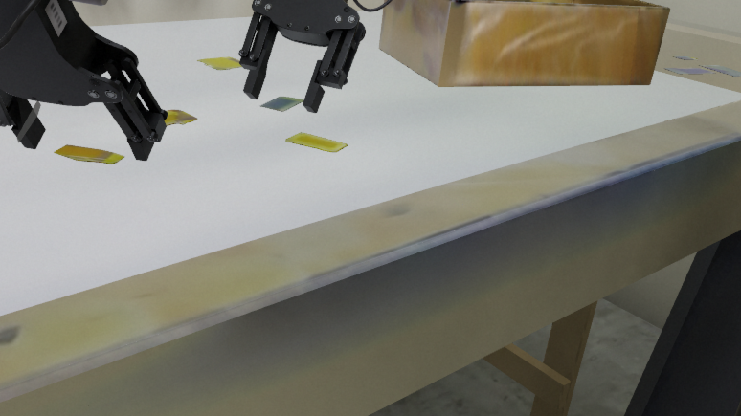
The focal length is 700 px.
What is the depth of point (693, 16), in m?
1.74
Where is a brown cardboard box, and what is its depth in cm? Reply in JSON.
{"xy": [535, 33], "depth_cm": 64.8}
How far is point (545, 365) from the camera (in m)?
1.43
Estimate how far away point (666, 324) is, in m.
1.10
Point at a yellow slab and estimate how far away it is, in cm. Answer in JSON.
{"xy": [107, 158], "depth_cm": 41.5}
